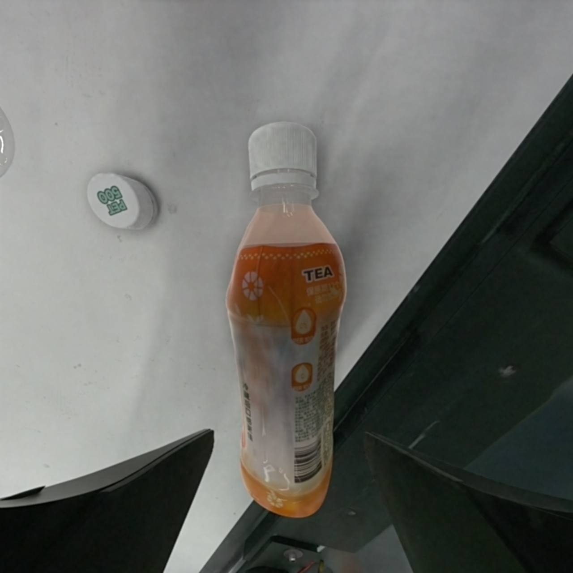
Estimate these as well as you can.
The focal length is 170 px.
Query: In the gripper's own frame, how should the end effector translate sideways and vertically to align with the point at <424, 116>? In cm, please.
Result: right by 7.9 cm, up by 17.5 cm
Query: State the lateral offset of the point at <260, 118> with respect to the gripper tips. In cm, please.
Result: left by 1.5 cm
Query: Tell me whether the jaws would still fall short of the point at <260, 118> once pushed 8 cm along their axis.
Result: nope
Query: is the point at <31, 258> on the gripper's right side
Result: nope
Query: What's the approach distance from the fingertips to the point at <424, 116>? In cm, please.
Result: about 3.7 cm
